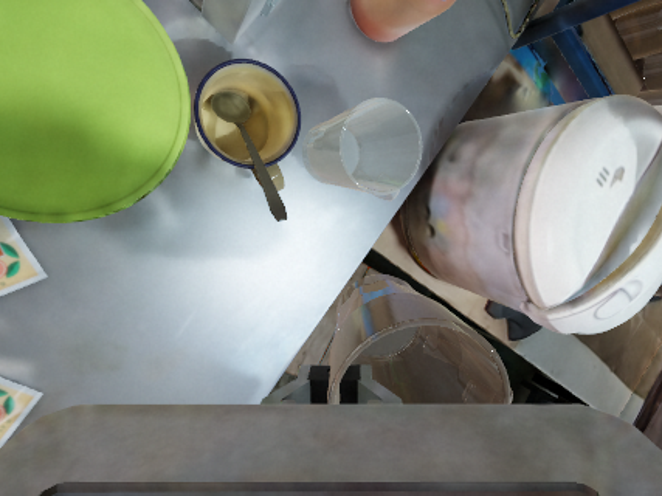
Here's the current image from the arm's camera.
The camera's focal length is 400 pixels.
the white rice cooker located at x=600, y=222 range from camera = 368 mm.
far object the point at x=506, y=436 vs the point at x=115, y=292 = The point at x=115, y=292.
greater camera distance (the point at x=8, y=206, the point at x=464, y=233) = The point at x=464, y=233.
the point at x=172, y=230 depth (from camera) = 388 mm.
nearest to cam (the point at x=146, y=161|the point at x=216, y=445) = The point at x=216, y=445.
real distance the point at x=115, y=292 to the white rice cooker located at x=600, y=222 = 460 mm.
